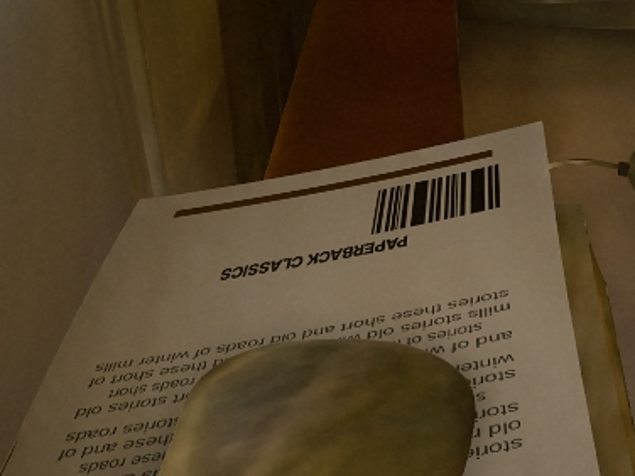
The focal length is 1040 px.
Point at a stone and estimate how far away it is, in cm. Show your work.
Location: (348, 429)
Edges: (163, 461), (466, 461)
Apparent span = 466 - 163 = 303 px
Real span ~ 4.8 cm
Depth = focal length * real span / apparent span = 1040 * 4.8 / 303 = 16.5 cm
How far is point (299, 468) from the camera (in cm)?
15.8
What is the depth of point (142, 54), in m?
0.37
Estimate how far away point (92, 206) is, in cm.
33.7
